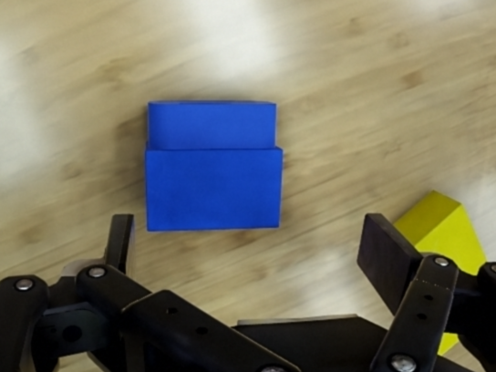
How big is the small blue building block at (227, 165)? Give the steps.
Physical size ~ 6.2 cm
Edges: (145, 165), (282, 165)
Size in pixels = 282 - 145 = 137 px
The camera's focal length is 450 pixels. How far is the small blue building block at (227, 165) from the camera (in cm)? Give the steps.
Distance from the camera = focal length * physical size / size in pixels = 450 * 6.2 / 137 = 20.4 cm
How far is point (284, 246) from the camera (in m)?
0.252
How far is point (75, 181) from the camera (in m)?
0.230
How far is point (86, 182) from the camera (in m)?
0.231
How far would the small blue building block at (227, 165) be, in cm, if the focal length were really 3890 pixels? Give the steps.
Distance from the camera = focal length * physical size / size in pixels = 3890 * 6.2 / 137 = 176.0 cm
